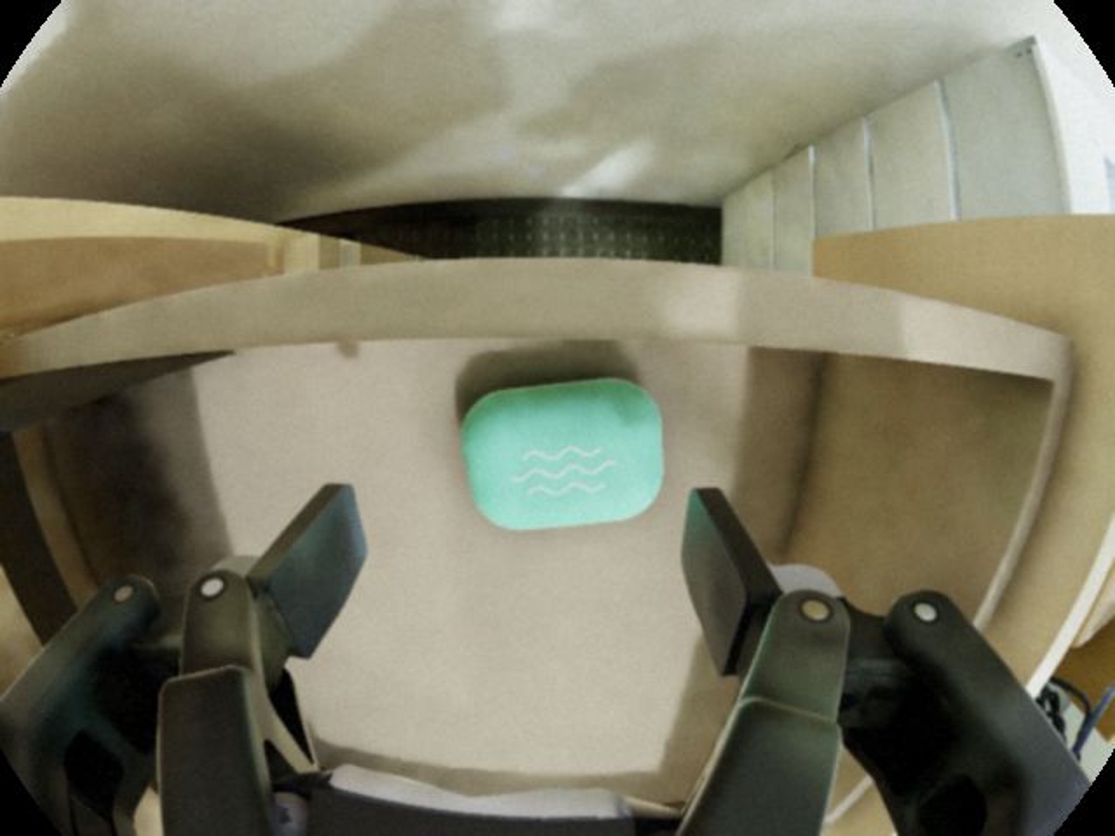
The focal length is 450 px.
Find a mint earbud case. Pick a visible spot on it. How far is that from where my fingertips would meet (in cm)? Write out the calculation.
Where the fingertips would meet: at (521, 506), depth ≈ 10.7 cm
Mint earbud case: at (575, 458), depth ≈ 12.4 cm
Ahead = object depth - fingertip depth = 12.4 - 10.7 = 1.7 cm
Right of the fingertips ≈ 1.4 cm
Down from the fingertips ≈ -1.0 cm
Distance = √(ahead² + right² + down²) = √(1.7² + 1.4² + (-1.0)²) = 2.4 cm
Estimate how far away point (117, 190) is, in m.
0.23
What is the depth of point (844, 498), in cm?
12.2
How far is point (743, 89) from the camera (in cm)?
19.8
